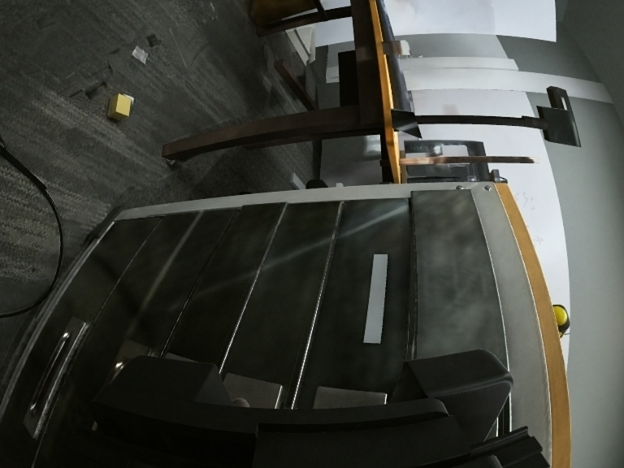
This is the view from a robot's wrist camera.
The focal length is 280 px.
Input: How far off is the yellow block at (123, 105) from whoever took this picture?
Output: 624 millimetres
Input: What's the camera's distance to the drawer at (262, 357)?
Output: 216 millimetres
Input: Compute the depth of pixel (511, 299) in camera coordinates.
Output: 195 millimetres
Input: I need the actual distance from the drawer at (262, 357) to pixel (43, 268), not the on-screen one.
Output: 633 millimetres
Input: If I drew a straight line from pixel (310, 344) to the yellow block at (123, 105), how long would it be?
Output: 809 millimetres
Input: camera distance: pixel (43, 268) less than pixel (257, 166)? (yes/no)
Output: Yes
Input: 200 millimetres: is pixel (16, 194) farther than that from the camera? (yes/no)
Output: Yes
